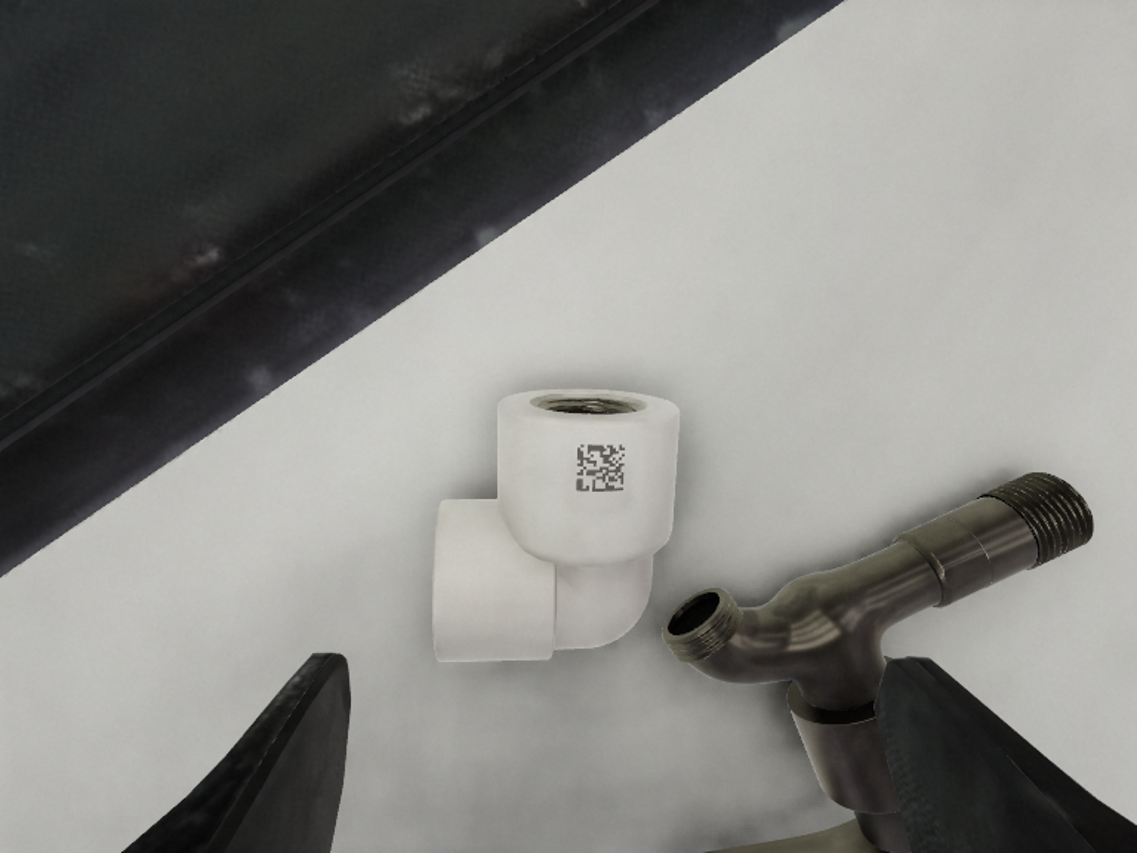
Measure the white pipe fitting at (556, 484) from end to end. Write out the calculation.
Actual size ~ 5.6 cm
Edges: (545, 658), (563, 389)
Size in the image = sqrt((563 - 545)**2 + (658 - 389)**2) = 270 px
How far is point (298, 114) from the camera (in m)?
0.136
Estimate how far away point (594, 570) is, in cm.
12.3
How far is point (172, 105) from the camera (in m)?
0.132
